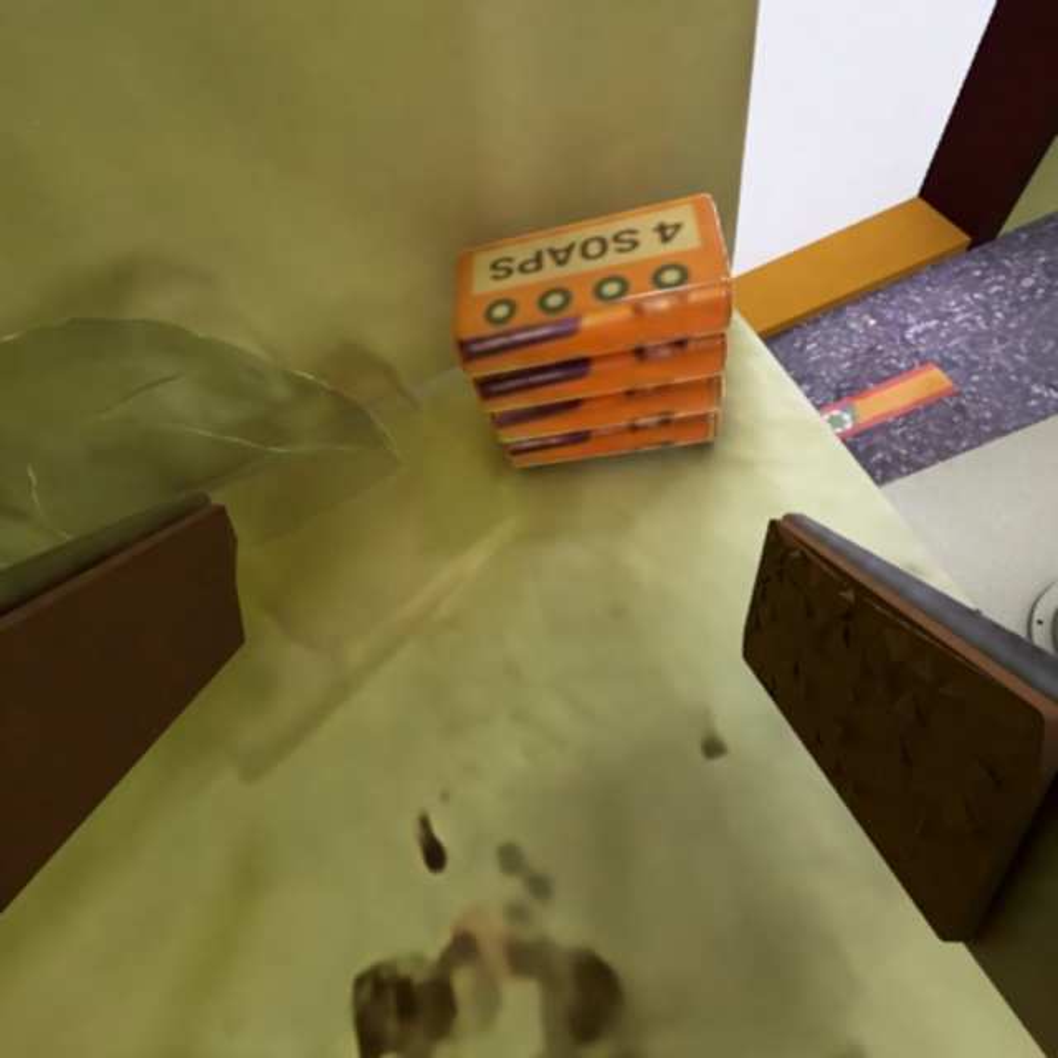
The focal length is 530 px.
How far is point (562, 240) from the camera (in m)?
0.141
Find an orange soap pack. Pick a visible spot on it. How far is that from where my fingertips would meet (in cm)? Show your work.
Where the fingertips would meet: pixel (498, 582), depth ≈ 8.8 cm
Orange soap pack: pixel (610, 338), depth ≈ 13.2 cm
Ahead = object depth − fingertip depth = 13.2 − 8.8 = 4.4 cm
Right of the fingertips ≈ 2.5 cm
Down from the fingertips ≈ -5.6 cm
Distance = √(ahead² + right² + down²) = √(4.4² + 2.5² + (-5.6)²) = 7.5 cm
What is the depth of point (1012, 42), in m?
1.036
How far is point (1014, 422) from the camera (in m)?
1.106
